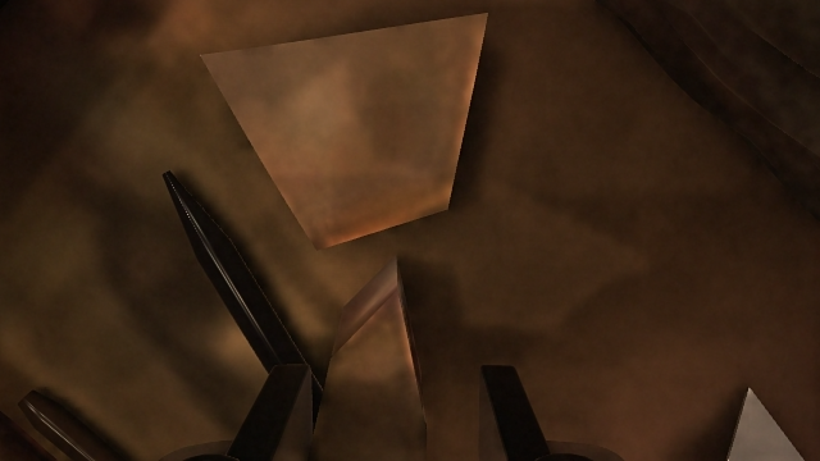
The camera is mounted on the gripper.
(1) Is the gripper currently to the right of the dark pen at column 268, row 327, so that it must move left? True or false?
Solution: true
(2) Is the gripper currently to the right of the spot at pixel column 201, row 328, so that it must move left? True or false?
Solution: true
(3) Is the gripper currently to the right of the spot at pixel column 147, row 423, so that it must move left? True or false?
Solution: true
(4) Is the gripper currently to the right of the spot at pixel column 187, row 250, so that it must move left? True or false?
Solution: true
(5) To center the gripper's aim on the dark pen at column 268, row 327, which vertical direction in the camera picture?
Solution: Up, in its own frame.
(6) Give the depth of the spot at pixel column 147, row 423 relative to the camera.
Solution: It's roughly 15.9cm from the lens.
(7) depth from camera for the dark pen at column 268, row 327
Solution: Approximately 14.7cm.
(8) How much up or down, in gripper terms, separates the jaws' aim from the spot at pixel column 187, row 250?
Solution: Move 2.8cm up.
